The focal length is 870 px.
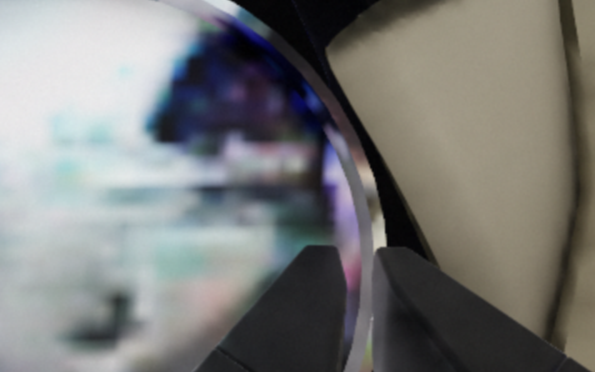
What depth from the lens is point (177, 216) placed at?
11.5 cm

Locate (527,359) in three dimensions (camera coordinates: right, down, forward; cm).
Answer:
(2.0, 1.5, 7.5)

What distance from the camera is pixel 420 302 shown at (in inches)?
3.44

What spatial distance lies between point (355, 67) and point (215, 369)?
1.045 ft

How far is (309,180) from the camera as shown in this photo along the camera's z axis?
0.381 ft

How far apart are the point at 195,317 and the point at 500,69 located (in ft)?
0.944

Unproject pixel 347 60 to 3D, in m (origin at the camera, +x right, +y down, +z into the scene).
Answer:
(0.022, -0.055, 0.382)

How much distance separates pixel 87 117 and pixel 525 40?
293mm

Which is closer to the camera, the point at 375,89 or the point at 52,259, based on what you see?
the point at 52,259

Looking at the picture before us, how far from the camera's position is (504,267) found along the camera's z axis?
1.188 ft

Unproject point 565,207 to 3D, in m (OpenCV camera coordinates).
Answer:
(0.111, 0.009, 0.363)

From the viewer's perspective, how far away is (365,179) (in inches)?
4.30

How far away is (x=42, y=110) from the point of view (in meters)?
0.115

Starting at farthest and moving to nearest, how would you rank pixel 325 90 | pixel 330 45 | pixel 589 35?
1. pixel 330 45
2. pixel 589 35
3. pixel 325 90

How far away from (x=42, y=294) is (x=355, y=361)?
0.041 metres

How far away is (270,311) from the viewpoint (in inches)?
3.29

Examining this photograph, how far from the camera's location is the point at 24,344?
112mm

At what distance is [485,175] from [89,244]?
0.277 metres

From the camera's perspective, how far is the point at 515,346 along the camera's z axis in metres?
0.078

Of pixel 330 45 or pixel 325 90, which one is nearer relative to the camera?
pixel 325 90

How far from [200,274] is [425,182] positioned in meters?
0.269

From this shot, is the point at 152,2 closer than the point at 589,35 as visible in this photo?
Yes

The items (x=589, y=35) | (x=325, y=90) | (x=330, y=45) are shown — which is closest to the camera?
(x=325, y=90)
